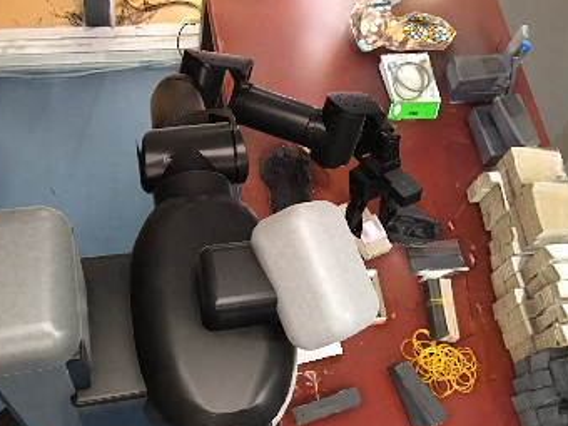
The dark grey rectangular slab seen at (x=450, y=258) — depth? [metres] Answer: 1.59
What's the z-distance of the point at (x=395, y=360) from the camera? [metres] Answer: 1.49
Quick one: depth of the point at (x=49, y=288)? [metres] Answer: 0.69
Taking depth into account, what's the distance between the dark grey rectangular slab seen at (x=450, y=258) and the point at (x=321, y=2)? [metres] Answer: 0.74
Is the point at (x=288, y=126) set back farther from the camera than the point at (x=49, y=126)? Reply YES or NO. Answer: NO
i need the depth for the point at (x=109, y=162)
[metres] Answer: 2.42
